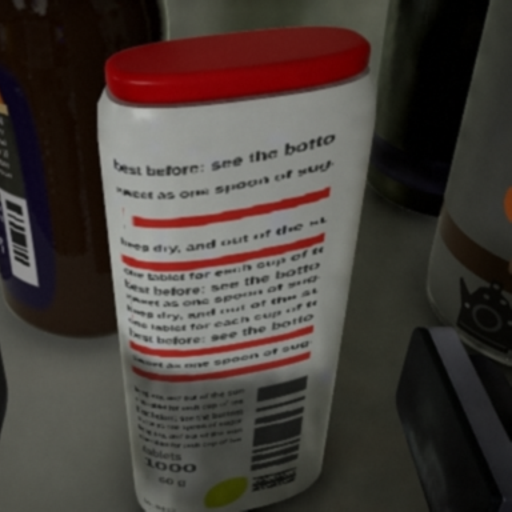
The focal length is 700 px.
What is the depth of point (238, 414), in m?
0.154
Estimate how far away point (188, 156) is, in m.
0.114
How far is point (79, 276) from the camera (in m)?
0.211
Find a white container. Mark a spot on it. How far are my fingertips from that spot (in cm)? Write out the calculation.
Where the fingertips would meet: at (201, 327), depth ≈ 13.8 cm
White container: at (286, 156), depth ≈ 11.7 cm
Forward = object depth - fingertip depth = 11.7 - 13.8 = -2.1 cm
Right of the fingertips ≈ 1.3 cm
Down from the fingertips ≈ -3.1 cm
Straight-line distance = sqrt(forward^2 + right^2 + down^2) = sqrt((-2.1)^2 + 1.3^2 + (-3.1)^2) = 4.0 cm
